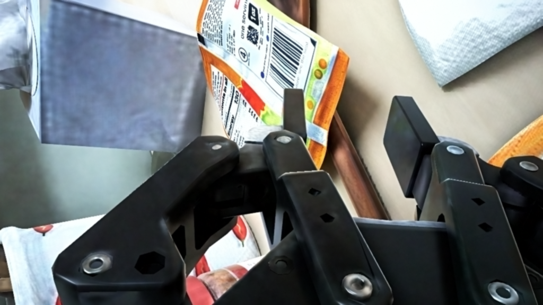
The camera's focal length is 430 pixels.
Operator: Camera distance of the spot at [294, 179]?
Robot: 0.100 m.
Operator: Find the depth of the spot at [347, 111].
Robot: 0.263 m.
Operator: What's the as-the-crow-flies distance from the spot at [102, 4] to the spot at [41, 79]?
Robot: 0.081 m.
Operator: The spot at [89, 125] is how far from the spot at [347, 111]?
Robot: 0.219 m.
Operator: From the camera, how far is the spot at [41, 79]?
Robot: 0.322 m.
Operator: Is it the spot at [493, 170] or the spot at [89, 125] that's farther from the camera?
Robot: The spot at [89, 125].
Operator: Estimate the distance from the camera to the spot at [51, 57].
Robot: 0.319 m.
